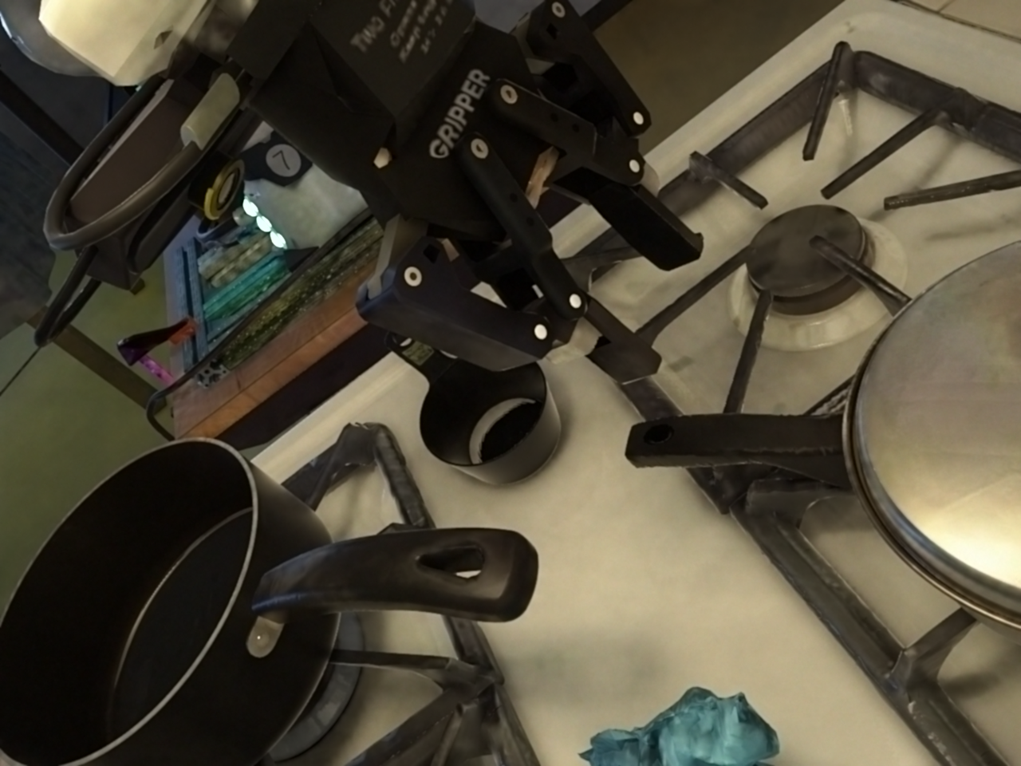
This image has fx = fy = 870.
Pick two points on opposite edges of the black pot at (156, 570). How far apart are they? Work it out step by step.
Real size ≈ 13.8 cm
Edge pixels: (269, 476), (269, 749)
Size in pixels = 749 - 476 = 273 px
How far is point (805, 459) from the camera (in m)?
0.349
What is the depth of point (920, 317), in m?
0.326
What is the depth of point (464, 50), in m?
0.283
